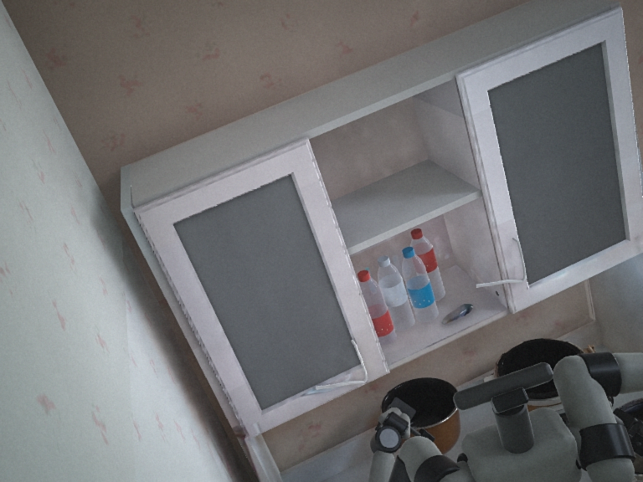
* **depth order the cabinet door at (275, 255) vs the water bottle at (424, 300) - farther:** water bottle
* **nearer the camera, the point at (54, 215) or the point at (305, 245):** point at (54, 215)
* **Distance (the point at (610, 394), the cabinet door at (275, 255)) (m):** 0.73
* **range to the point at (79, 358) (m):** 0.85
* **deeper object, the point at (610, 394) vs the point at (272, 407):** point at (272, 407)
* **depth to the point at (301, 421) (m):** 2.04
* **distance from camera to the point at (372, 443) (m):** 1.59
